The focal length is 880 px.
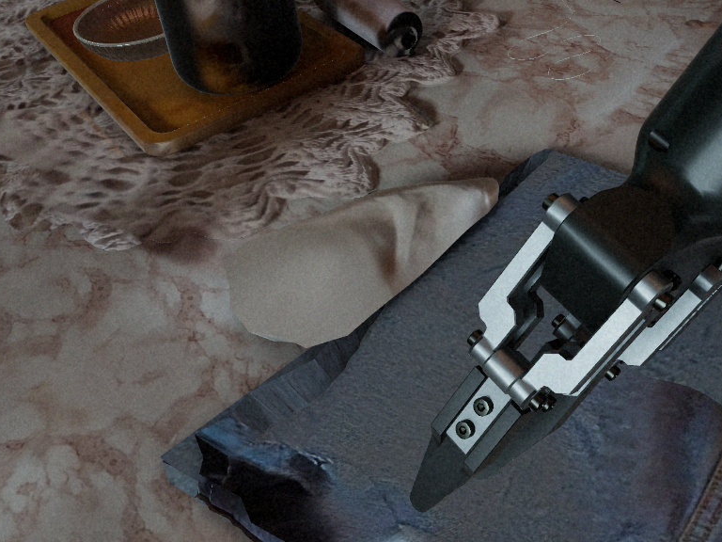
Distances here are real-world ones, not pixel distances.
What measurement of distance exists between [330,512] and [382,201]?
0.681 feet

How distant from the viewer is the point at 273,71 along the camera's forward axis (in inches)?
28.46

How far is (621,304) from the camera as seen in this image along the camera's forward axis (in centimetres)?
22.7

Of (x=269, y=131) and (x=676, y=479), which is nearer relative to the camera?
(x=676, y=479)

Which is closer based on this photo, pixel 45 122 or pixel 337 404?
pixel 337 404

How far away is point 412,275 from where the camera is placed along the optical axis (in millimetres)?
535

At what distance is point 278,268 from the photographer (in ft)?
1.730

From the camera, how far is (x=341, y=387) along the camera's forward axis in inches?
19.12

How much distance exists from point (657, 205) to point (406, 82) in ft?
1.695

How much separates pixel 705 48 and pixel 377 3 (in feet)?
1.784

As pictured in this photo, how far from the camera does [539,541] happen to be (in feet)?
1.317

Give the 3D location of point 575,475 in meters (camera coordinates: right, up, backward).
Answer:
(0.103, -0.098, -0.424)

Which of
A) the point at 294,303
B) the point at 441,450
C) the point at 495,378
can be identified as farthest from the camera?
the point at 294,303

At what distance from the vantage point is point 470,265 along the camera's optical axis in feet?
1.787

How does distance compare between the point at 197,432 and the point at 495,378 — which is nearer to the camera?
the point at 495,378

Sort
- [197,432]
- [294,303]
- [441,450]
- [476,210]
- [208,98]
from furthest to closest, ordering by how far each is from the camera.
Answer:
[208,98] > [476,210] > [294,303] > [197,432] > [441,450]

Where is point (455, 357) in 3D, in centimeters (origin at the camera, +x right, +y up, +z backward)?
(5.2, -4.8, -49.0)

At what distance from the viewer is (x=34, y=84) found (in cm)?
81.3

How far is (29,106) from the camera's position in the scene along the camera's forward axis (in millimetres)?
781

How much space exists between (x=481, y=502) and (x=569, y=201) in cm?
22.7

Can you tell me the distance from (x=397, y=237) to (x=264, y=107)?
232mm

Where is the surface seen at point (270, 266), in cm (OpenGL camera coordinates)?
(-5.4, 0.3, -53.1)

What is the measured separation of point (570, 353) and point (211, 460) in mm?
263
